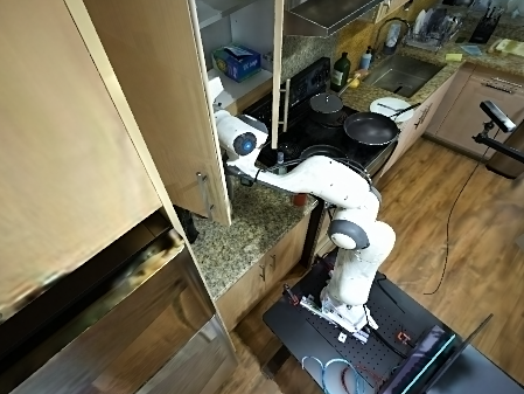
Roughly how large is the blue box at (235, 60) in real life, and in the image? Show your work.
Real size ≈ 20.6 cm
Endpoints: (217, 50), (257, 73)
Apparent size = √((257 - 217)² + (73 - 50)²) = 46 px
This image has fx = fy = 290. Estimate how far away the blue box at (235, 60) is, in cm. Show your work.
Distance from the camera = focal length · real size / apparent size = 290 · 20.6 / 46 = 129.9 cm
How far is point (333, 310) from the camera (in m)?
1.271
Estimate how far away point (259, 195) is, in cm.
168.9
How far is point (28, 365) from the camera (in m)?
0.503
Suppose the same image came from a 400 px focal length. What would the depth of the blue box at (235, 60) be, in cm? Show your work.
Distance from the camera = focal length · real size / apparent size = 400 · 20.6 / 46 = 179.1 cm
